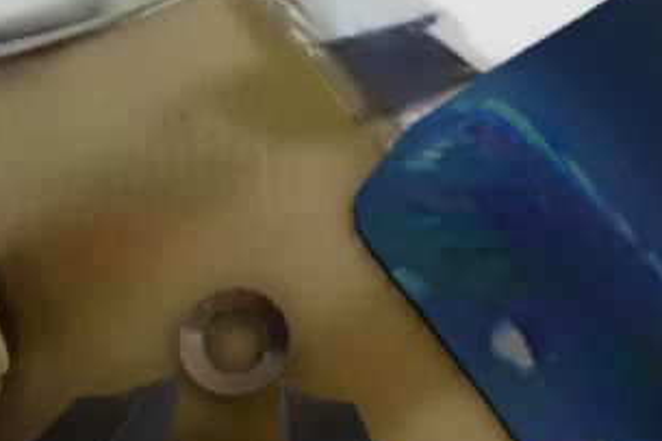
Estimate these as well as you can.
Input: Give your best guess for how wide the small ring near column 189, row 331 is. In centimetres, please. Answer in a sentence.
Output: In reality, the small ring near column 189, row 331 is 3.2 centimetres wide.
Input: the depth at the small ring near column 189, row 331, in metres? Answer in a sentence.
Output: Seen from the camera, the small ring near column 189, row 331 lies at a depth of 0.142 metres.
